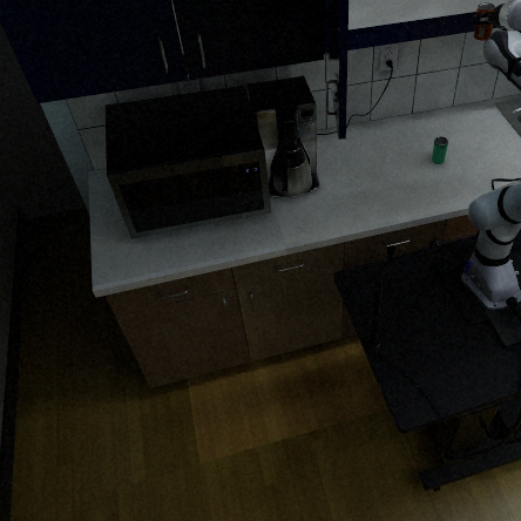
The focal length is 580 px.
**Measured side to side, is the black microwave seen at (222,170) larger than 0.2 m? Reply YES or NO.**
YES

